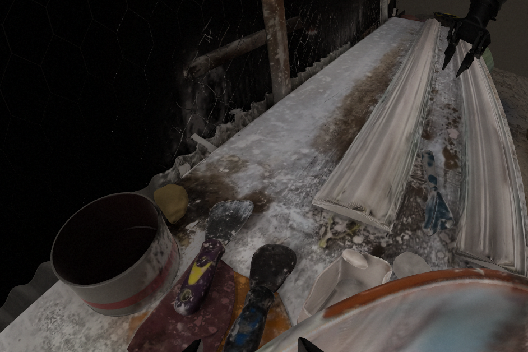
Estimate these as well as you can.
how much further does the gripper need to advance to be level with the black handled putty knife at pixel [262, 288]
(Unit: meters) 0.225 m
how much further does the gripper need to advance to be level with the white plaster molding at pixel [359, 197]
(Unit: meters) 0.294 m
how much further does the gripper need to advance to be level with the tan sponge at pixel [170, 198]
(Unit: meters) 0.357 m
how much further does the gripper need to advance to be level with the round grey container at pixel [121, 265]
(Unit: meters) 0.303 m
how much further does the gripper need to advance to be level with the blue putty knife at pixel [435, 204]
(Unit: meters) 0.292 m
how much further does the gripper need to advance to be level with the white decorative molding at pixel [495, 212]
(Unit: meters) 0.224 m
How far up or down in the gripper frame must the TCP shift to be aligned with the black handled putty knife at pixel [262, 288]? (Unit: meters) down 0.067 m
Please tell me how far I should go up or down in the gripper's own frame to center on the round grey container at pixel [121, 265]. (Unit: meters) down 0.071 m
